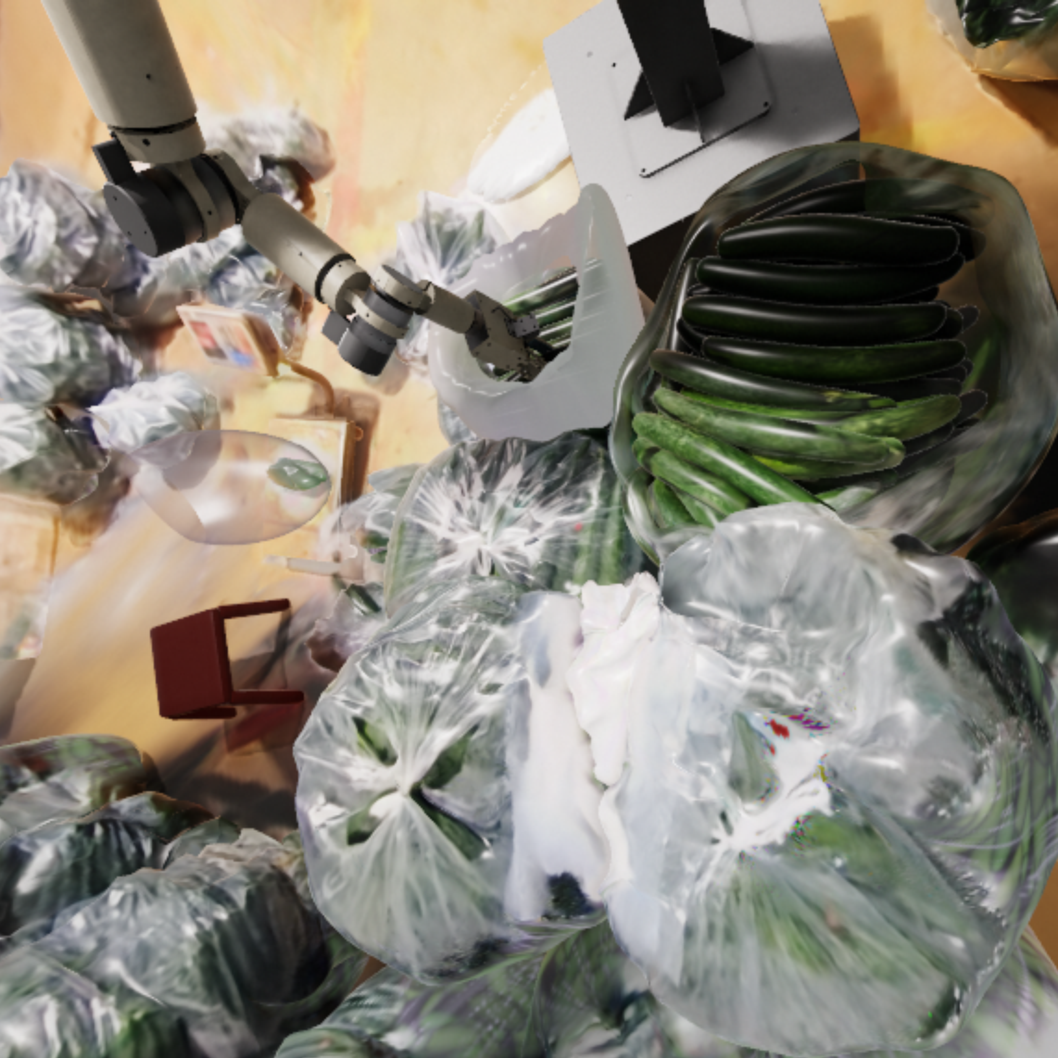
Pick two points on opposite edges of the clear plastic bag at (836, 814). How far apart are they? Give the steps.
Real span ≈ 50.5 cm
Edge pixels: (775, 1052), (909, 533)
Apparent span = sqrt((909 - 775)^2 + (1052 - 533)^2) = 536 px
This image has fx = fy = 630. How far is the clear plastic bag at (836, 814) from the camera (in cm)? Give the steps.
Depth = focal length * real span / apparent span = 630 * 50.5 / 536 = 59.4 cm
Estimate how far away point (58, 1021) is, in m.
1.124
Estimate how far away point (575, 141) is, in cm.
126.6
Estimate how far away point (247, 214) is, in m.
0.743
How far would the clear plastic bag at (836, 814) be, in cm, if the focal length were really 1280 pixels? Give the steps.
Depth = focal length * real span / apparent span = 1280 * 50.5 / 536 = 120.6 cm
